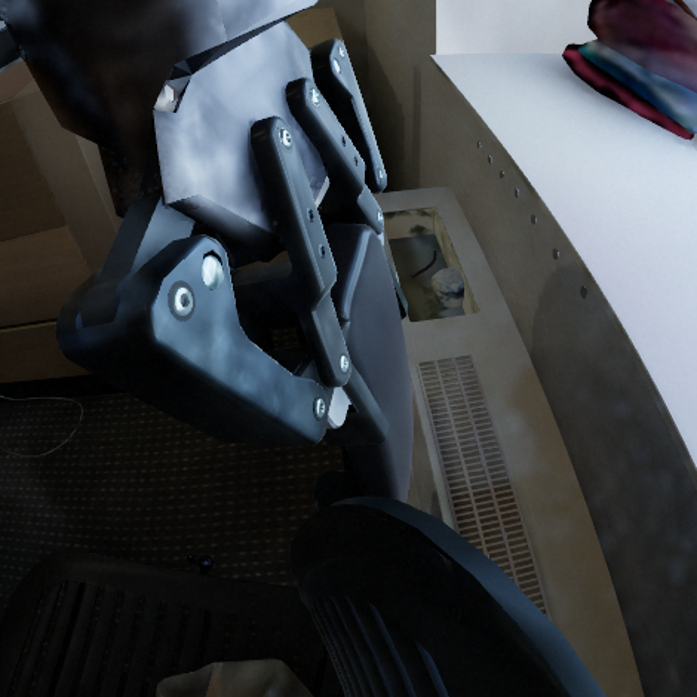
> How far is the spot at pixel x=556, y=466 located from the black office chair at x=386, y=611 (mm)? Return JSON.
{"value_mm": 295}
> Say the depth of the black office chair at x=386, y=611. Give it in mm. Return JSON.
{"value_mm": 140}
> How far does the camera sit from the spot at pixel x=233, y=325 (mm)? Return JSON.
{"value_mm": 85}
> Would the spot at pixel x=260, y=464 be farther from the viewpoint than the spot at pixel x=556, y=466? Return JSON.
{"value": true}
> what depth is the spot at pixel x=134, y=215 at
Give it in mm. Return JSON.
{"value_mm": 83}
